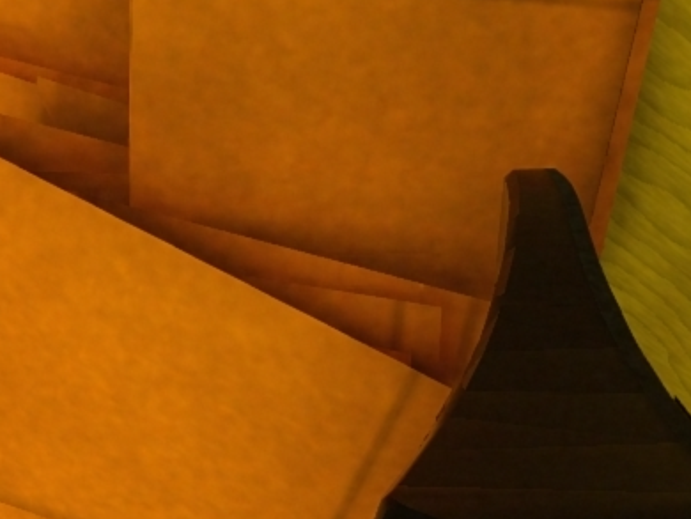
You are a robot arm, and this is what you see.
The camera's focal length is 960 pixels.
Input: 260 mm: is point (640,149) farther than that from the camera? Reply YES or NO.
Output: NO
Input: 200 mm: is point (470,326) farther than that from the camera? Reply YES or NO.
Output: NO
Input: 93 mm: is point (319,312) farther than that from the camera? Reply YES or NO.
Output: YES
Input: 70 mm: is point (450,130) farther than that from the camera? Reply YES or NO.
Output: YES
